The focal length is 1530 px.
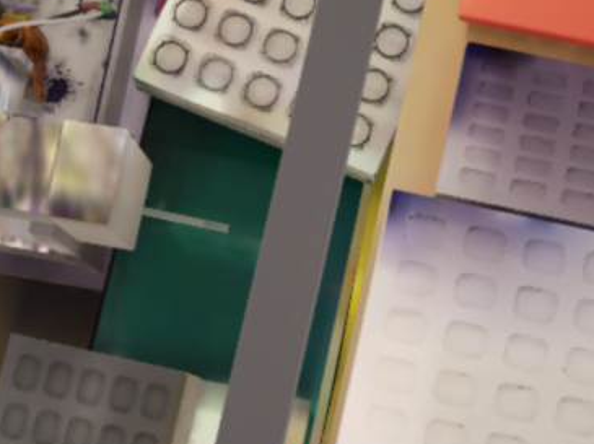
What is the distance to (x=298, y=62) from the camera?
2.10m

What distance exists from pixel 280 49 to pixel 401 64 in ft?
0.55

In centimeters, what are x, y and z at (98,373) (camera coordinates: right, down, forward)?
(-25.8, 19.6, 199.9)

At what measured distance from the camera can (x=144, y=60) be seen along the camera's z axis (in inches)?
83.00

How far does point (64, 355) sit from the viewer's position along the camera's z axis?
6.562 feet

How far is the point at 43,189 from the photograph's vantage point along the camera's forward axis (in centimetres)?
183.5

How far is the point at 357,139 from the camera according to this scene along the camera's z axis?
6.830 ft

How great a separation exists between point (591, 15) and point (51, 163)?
0.66 metres

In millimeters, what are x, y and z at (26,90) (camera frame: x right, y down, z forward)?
(-355, -173, 2010)

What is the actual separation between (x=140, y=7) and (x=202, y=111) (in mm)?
281

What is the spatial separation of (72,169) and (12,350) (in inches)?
11.87

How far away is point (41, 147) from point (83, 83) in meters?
0.40

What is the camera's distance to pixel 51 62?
2235 millimetres

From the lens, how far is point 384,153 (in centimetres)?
207.7

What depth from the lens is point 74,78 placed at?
2.23m

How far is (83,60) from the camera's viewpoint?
2.23 m

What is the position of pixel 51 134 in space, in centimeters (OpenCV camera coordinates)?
(-29.6, -10.6, 184.5)

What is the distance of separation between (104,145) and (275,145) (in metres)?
0.37
